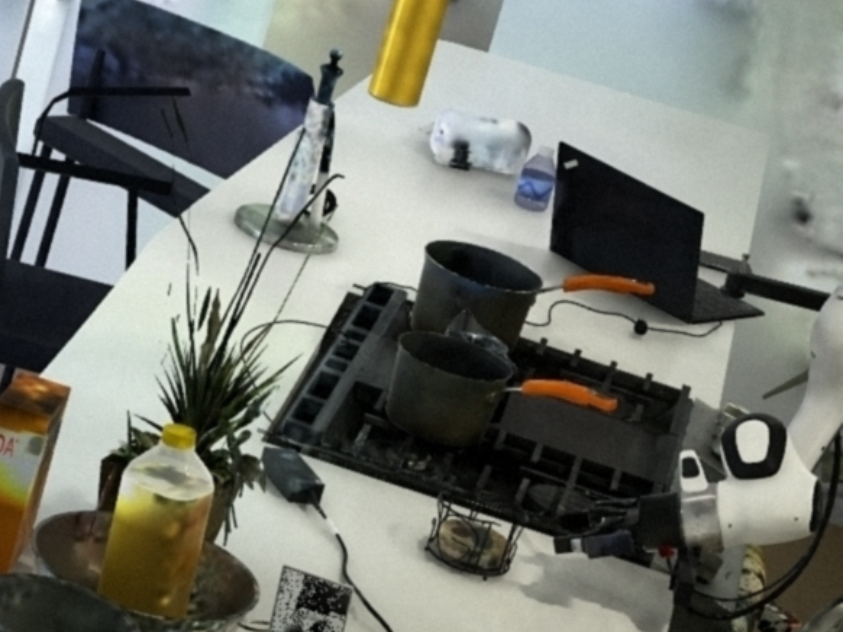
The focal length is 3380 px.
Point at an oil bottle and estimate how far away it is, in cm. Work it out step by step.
Position in the image: (145, 567)
Edge pixels: (116, 508), (205, 527)
Size in the image = √((205 − 116)² + (527 − 508)²) = 91 px
True size ≈ 10.8 cm
Depth = focal length × true size / size in the image = 3380 × 10.8 / 91 = 401.1 cm
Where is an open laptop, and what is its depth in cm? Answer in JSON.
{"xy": [656, 235], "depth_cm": 574.2}
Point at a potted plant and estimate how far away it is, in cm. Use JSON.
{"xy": [212, 390], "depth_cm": 403.8}
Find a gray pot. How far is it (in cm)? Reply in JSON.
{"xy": [458, 386], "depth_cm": 475.8}
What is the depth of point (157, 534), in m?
3.92
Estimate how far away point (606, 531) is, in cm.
443.5
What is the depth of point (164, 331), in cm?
503.1
